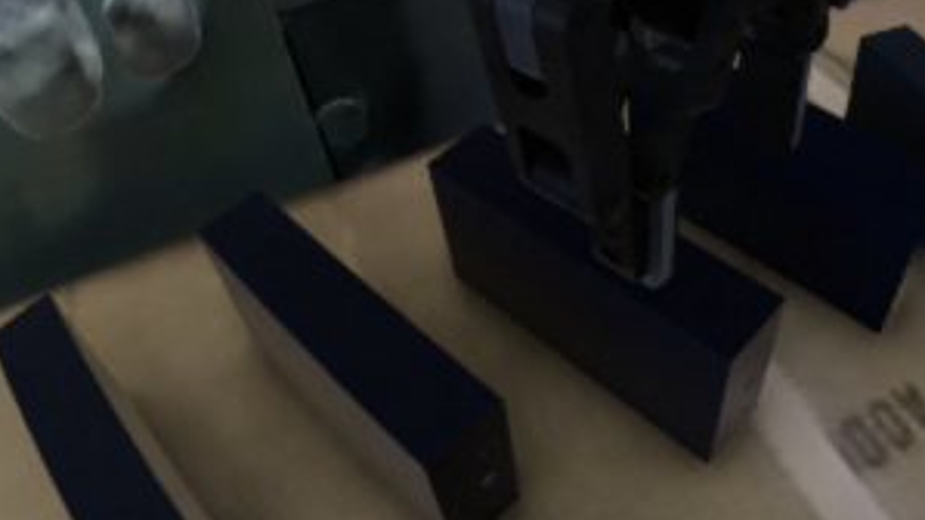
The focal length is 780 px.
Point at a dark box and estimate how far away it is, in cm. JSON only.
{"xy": [422, 425], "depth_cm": 24.0}
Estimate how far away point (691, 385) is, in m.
0.267
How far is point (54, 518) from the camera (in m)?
0.313
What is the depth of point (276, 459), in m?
0.326
